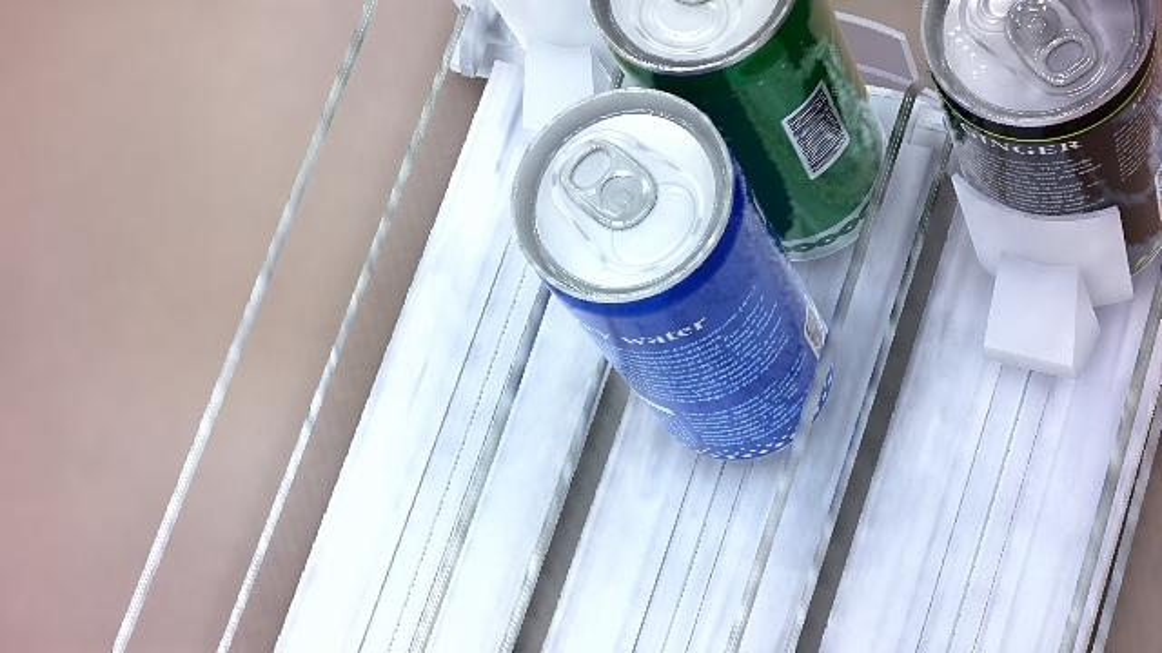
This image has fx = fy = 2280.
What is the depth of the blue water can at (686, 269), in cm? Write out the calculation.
Actual size ≈ 5.0 cm
Edge pixels: (588, 336), (766, 217)
Apparent size = √((766 − 588)² + (336 − 217)²) = 214 px
Depth = focal length × actual size / apparent size = 2280 × 5.0 / 214 = 53.3 cm
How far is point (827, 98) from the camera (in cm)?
55.8
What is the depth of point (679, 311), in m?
0.513
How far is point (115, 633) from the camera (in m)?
0.668
